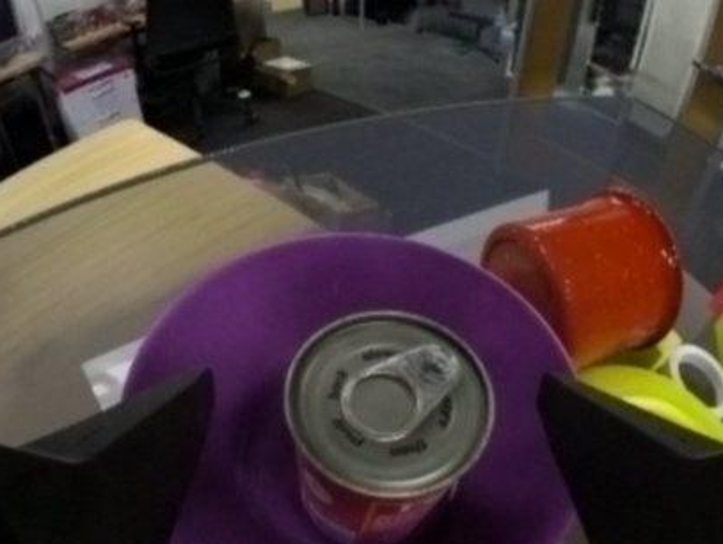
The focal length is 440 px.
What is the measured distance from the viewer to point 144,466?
0.221 ft

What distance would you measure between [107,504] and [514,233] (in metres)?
0.19

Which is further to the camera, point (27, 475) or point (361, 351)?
point (361, 351)

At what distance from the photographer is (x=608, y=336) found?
17.9 cm

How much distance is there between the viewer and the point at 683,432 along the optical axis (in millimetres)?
66

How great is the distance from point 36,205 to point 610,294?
17.84 inches

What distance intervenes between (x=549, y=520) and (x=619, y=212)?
15.4 centimetres

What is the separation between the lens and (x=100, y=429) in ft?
0.21

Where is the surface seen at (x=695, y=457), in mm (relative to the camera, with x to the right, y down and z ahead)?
(57, 29, 55)

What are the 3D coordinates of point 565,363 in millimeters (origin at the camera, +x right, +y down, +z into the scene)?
(75, 31, 146)

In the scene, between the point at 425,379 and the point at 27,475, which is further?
the point at 425,379

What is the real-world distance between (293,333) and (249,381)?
0.03 metres

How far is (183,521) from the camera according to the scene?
11.9 cm

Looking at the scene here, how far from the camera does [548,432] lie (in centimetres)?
10.1

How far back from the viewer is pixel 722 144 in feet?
4.16

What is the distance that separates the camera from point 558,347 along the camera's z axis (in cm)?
15.1

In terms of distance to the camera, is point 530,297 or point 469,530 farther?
point 530,297
